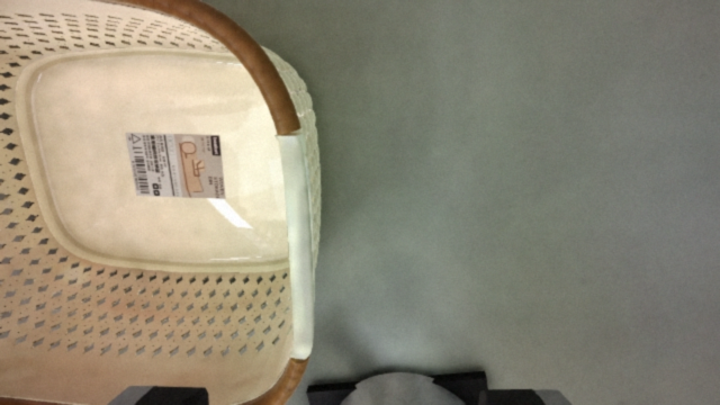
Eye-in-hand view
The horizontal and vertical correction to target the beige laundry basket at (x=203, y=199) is five inches left and two inches up.
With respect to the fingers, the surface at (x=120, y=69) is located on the left.
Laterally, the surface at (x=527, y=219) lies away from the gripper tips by five inches right.
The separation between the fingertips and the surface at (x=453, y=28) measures eleven inches.
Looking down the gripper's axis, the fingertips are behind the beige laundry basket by ten inches.
